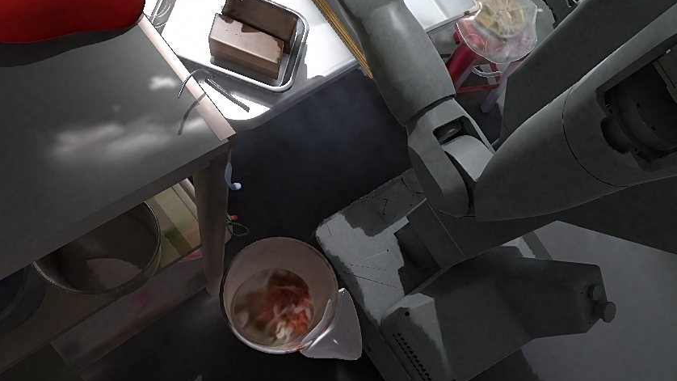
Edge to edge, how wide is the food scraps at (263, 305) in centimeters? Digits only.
19.4
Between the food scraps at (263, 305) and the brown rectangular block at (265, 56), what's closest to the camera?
brown rectangular block
